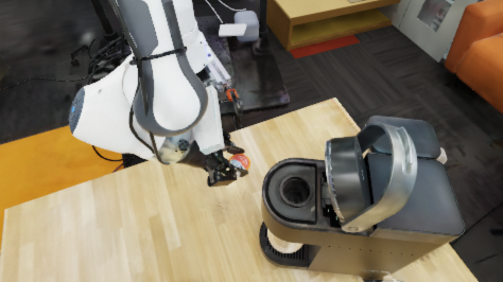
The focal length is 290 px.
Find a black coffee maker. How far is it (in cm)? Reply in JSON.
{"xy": [343, 205], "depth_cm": 37.8}
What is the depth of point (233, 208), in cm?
71.4
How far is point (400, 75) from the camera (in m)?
2.17
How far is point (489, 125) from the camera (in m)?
1.91
